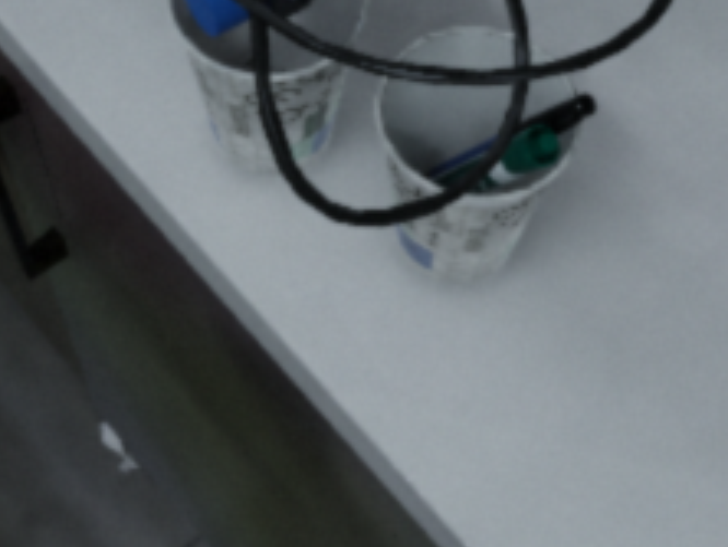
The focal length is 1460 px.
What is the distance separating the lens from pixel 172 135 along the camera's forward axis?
0.747 meters

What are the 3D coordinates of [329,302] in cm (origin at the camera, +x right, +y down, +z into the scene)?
(-1.6, 1.4, 70.9)

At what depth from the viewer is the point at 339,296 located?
71.1 centimetres

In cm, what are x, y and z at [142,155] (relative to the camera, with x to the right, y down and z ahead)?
(-11.0, -6.0, 74.1)

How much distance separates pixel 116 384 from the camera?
126.0 centimetres

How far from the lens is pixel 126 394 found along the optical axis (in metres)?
1.250

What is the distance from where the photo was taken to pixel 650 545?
2.171 feet

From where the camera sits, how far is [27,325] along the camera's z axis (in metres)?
1.622

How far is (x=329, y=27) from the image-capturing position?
0.710 m

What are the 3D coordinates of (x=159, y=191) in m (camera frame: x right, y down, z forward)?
(-0.101, -0.041, 0.733)

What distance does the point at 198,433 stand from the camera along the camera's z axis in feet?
3.578

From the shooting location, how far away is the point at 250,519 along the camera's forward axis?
113.6cm
